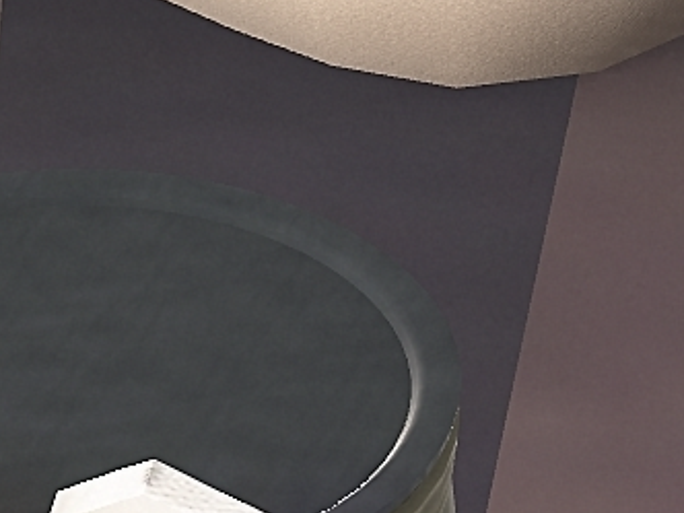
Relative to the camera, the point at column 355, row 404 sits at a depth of 6.1 ft.
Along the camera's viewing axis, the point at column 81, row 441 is 6.0 ft out.
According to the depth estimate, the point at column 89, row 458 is 6.0 ft from the camera.
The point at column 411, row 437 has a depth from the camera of 6.0 ft.
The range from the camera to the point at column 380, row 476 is 5.9 ft.
